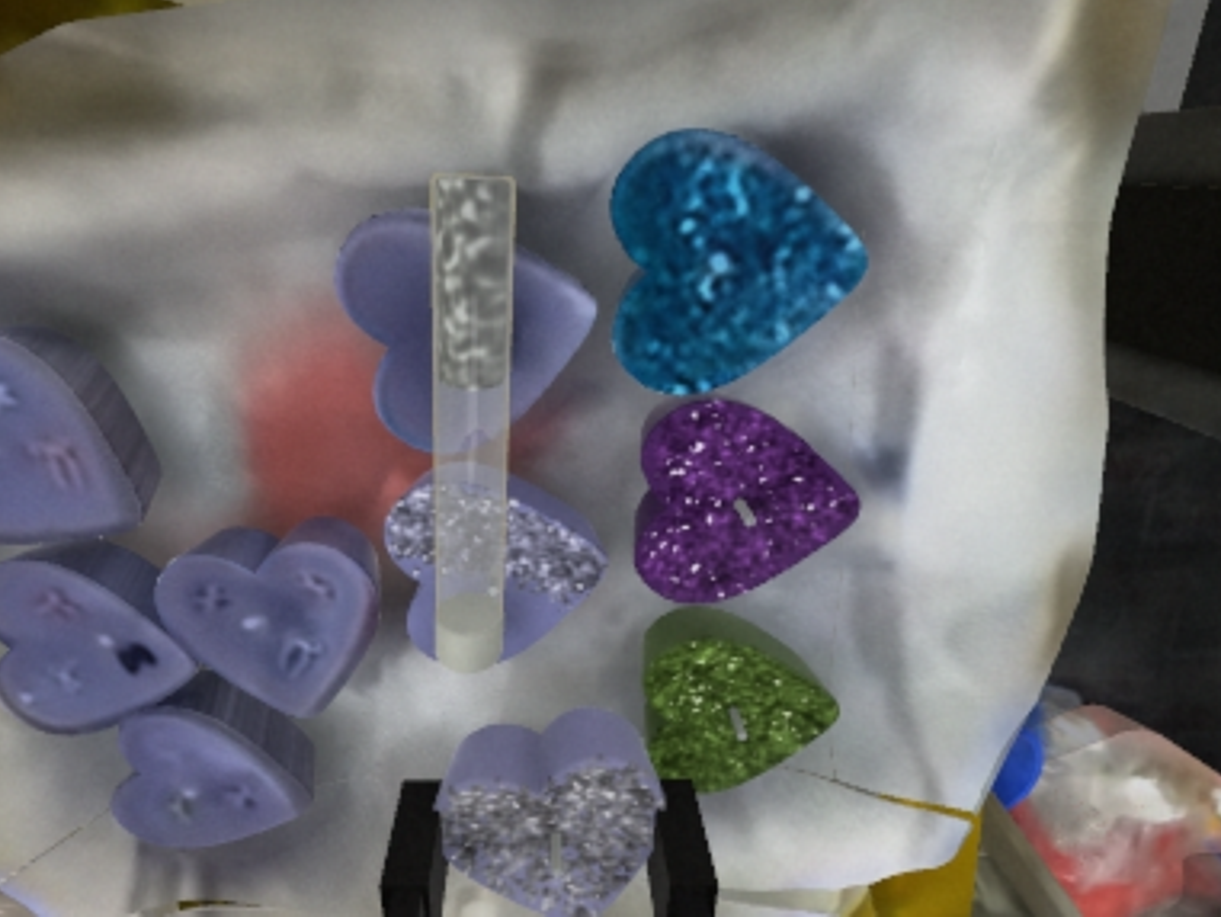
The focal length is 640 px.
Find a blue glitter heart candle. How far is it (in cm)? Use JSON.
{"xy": [745, 299], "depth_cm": 9.6}
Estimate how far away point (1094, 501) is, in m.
0.096
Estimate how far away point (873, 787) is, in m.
0.127
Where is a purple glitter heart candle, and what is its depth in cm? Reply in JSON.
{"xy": [719, 533], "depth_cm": 10.9}
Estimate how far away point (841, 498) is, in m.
0.105
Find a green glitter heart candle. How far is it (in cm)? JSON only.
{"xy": [703, 658], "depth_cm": 11.7}
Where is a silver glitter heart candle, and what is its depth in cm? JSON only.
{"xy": [543, 799], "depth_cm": 10.1}
